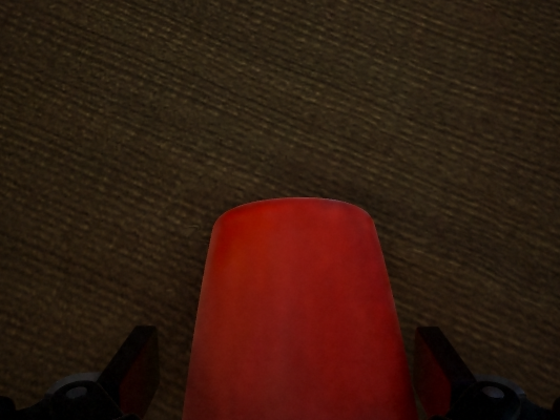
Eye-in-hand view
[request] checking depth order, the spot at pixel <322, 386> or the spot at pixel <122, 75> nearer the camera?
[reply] The spot at pixel <322, 386>
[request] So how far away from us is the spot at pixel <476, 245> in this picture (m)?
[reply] 0.199 metres
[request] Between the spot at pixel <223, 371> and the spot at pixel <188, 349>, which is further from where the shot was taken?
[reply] The spot at pixel <188, 349>
